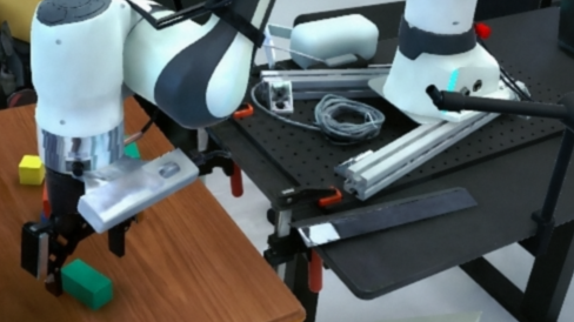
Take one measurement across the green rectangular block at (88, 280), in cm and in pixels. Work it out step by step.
Actual size ≈ 3.8 cm
Endpoints: (77, 298), (95, 270)
Size in the image = sqrt((95 - 77)^2 + (298 - 270)^2) = 33 px
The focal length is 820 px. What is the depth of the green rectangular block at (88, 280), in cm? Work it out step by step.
Depth = focal length * actual size / size in the image = 820 * 3.8 / 33 = 94.4 cm
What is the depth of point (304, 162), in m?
1.273
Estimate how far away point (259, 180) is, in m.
1.239
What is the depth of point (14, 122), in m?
1.275
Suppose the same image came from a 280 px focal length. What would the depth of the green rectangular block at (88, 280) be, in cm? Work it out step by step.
Depth = focal length * actual size / size in the image = 280 * 3.8 / 33 = 32.2 cm
